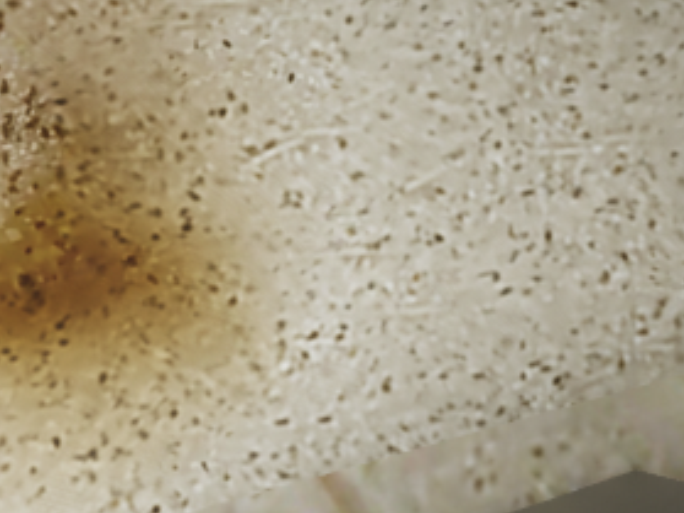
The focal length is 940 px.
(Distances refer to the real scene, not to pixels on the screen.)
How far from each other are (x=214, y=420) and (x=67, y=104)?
34.9cm

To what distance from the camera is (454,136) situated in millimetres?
967

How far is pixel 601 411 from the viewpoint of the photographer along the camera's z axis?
94.9 cm

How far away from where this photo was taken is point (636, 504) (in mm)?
788

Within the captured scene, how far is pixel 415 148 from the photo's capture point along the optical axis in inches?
37.86

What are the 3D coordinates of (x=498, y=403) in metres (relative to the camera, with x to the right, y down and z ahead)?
(0.152, 0.144, 0.939)

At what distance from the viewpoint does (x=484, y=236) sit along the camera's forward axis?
3.143 feet

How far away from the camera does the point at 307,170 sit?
3.106ft

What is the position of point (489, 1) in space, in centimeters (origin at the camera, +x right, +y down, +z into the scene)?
(15.0, -26.3, 98.9)

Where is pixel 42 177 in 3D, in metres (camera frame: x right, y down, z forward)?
(-0.299, -0.078, 0.917)

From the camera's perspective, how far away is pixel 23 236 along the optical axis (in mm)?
908

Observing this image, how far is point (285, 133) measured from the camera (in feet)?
3.113

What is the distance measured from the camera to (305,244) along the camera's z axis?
0.937m
